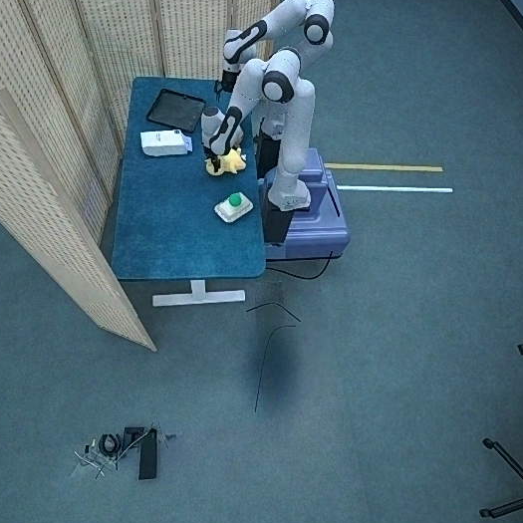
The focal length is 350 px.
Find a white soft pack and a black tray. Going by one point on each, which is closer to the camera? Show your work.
White soft pack: pixel (166, 141), depth ≈ 183.6 cm
Black tray: pixel (172, 115), depth ≈ 202.4 cm
Compare the depths: 183.6 < 202.4
Answer: white soft pack
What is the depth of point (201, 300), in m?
2.275
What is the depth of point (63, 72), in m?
1.758
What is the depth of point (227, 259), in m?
1.639
